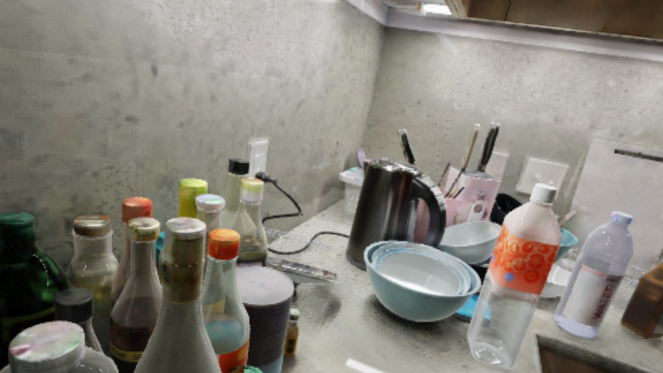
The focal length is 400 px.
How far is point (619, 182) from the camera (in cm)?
116.9
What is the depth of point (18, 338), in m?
0.26
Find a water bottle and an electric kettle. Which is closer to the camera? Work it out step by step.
Water bottle: at (603, 245), depth ~ 74.8 cm
Electric kettle: at (373, 214), depth ~ 88.1 cm
Comparison: 74.8 < 88.1
Answer: water bottle
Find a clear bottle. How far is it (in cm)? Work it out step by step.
Location: (508, 268)
Edges: (488, 363), (547, 185)
Apparent size = sqrt((547 - 488)**2 + (363 - 185)**2) = 188 px
Real size ~ 30.2 cm
Distance = focal length * real size / apparent size = 400 * 30.2 / 188 = 64.3 cm
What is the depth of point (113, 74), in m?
0.46
